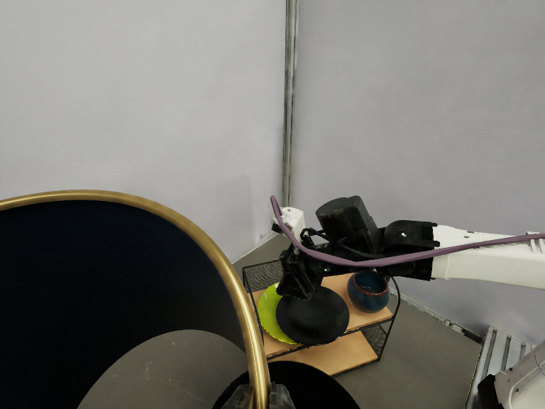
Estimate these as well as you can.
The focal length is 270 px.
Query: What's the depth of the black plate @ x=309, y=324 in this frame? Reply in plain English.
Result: From the viewpoint of this photo, the black plate @ x=309, y=324 is 21 in away.
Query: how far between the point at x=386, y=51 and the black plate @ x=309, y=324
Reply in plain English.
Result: The vector from the point at x=386, y=51 to the black plate @ x=309, y=324 has a length of 27 in.
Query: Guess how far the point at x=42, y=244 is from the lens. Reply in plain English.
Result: The distance from the camera to the point at x=42, y=244 is 7 in.
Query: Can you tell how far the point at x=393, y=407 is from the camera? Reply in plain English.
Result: The camera is separated from the point at x=393, y=407 by 23 in.
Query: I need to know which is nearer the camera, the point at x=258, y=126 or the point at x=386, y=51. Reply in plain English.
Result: In this photo, of the point at x=258, y=126 and the point at x=386, y=51, the one closer to the camera is the point at x=386, y=51.
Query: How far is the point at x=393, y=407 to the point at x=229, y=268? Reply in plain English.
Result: The direct distance between the point at x=393, y=407 and the point at x=229, y=268 works out to 26 in.
